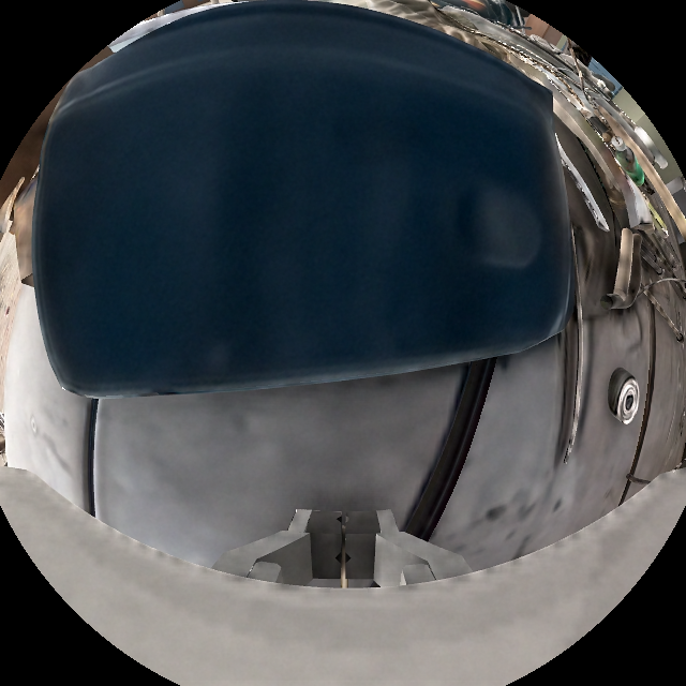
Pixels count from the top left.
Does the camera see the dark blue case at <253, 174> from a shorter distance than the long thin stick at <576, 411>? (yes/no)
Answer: yes
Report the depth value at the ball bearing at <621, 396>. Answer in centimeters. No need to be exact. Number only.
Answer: 8
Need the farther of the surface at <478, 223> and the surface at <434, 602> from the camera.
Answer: surface at <478, 223>
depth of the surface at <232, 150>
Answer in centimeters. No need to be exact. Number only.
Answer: 4
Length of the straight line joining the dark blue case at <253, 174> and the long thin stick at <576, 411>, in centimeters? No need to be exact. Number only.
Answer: 14
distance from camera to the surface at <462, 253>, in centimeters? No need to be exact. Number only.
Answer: 6
